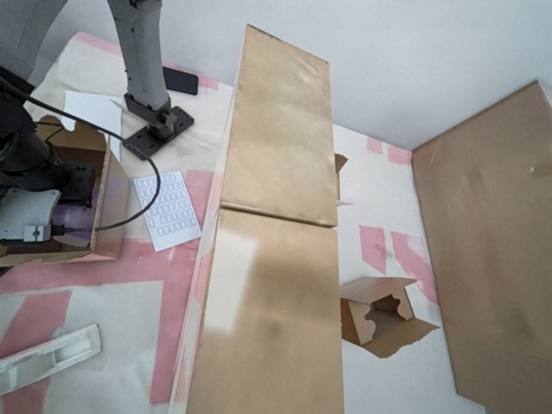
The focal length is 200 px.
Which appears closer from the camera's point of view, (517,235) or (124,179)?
(124,179)

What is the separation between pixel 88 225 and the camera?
39.1 centimetres

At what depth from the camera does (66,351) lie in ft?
1.26

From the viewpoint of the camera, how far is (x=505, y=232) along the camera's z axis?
0.65 m

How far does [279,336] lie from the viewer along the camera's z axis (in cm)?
14.2

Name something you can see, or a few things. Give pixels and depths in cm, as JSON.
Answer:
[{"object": "white label sheet", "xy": [166, 222], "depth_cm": 52.1}, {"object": "open cardboard box", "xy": [392, 321], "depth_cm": 55.8}, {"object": "black phone", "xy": [184, 79], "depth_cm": 65.4}, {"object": "white tape dispenser", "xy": [15, 368], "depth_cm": 30.5}]

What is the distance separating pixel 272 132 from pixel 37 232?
0.34 meters

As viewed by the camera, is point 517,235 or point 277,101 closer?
point 277,101

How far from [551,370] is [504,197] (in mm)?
476

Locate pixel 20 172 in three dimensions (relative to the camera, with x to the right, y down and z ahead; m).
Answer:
(-0.325, -0.044, 0.259)

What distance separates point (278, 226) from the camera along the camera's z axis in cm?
16.6

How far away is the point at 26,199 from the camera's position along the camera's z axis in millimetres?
279

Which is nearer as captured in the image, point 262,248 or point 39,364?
point 262,248

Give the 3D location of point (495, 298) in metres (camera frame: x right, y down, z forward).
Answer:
(0.696, 0.292, 0.646)

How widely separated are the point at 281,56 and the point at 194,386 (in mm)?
296

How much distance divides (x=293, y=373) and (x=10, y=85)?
342 mm

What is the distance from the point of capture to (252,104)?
191 millimetres

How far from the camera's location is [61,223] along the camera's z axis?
1.112 feet
